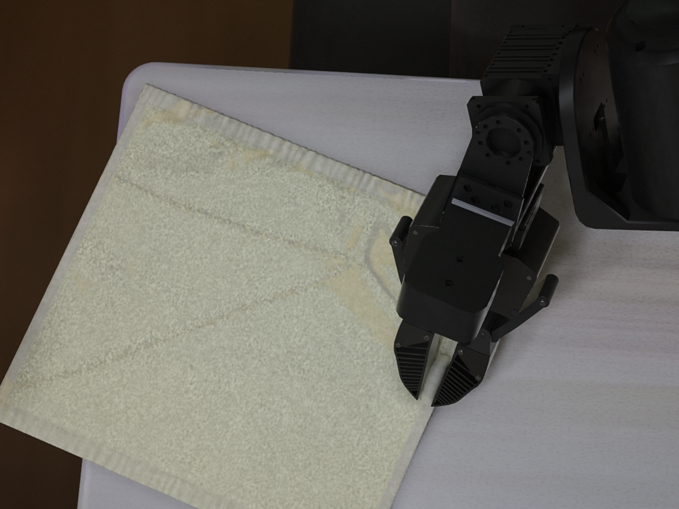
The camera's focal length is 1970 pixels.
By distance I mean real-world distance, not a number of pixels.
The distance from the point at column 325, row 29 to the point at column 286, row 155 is 1.5 feet.
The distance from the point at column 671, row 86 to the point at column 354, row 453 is 1.2 feet.
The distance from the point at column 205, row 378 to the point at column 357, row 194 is 0.5 feet.
